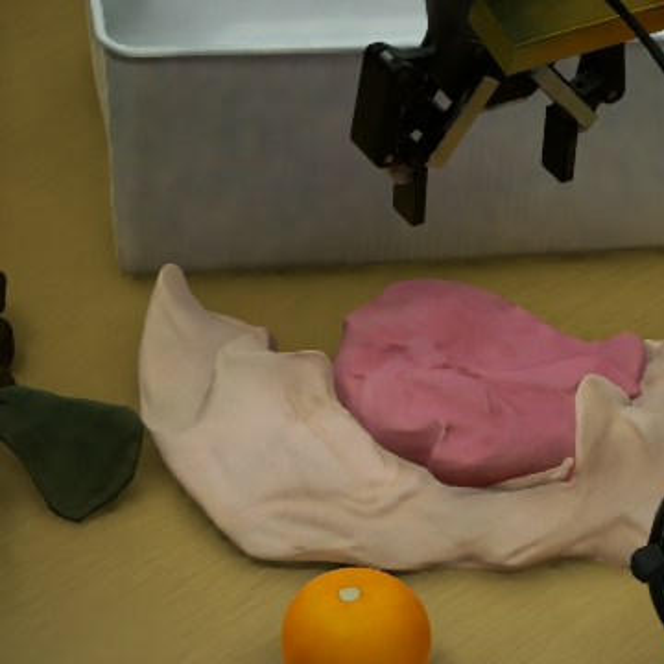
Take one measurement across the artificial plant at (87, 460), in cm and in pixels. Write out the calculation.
Real size: about 6.8 cm
Edge pixels: (7, 445), (134, 470)
Size in the image = sqrt((134 - 7)^2 + (470 - 445)^2) = 129 px
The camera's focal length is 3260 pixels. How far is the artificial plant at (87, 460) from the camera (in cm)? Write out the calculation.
Depth = focal length * real size / size in the image = 3260 * 6.8 / 129 = 171.8 cm
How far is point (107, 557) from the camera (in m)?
1.69
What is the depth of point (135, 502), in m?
1.72
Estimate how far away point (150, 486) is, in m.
1.74
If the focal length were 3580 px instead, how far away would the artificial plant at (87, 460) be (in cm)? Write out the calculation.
Depth = focal length * real size / size in the image = 3580 * 6.8 / 129 = 188.7 cm
